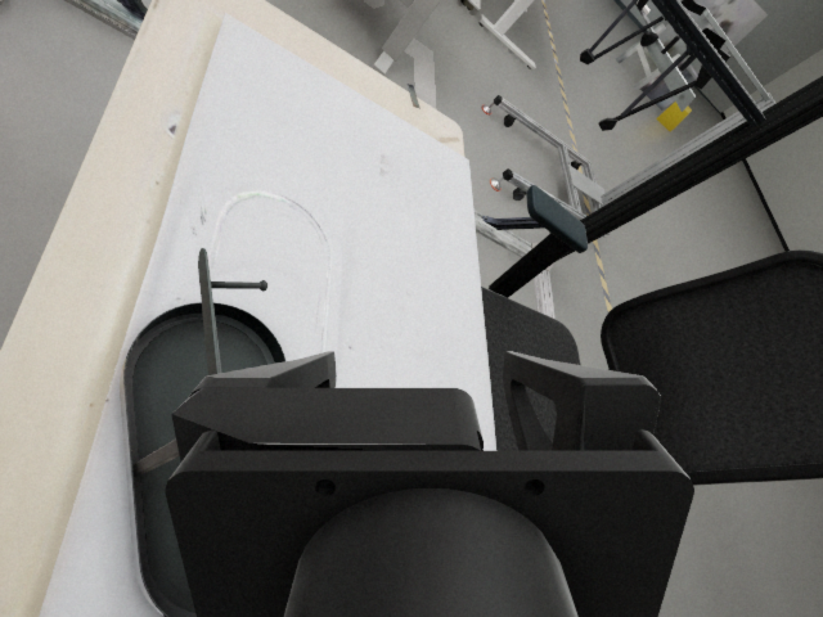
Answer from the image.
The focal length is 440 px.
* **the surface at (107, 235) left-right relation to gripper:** left
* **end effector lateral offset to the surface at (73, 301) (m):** 0.334 to the left
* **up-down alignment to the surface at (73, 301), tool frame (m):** 0.058 down
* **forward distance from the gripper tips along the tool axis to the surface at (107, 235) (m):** 0.301
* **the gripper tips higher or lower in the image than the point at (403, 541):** higher
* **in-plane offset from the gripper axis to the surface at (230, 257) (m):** 0.219 to the left / 0.042 down
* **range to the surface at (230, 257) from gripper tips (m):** 0.410
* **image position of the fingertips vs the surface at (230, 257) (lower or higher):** lower
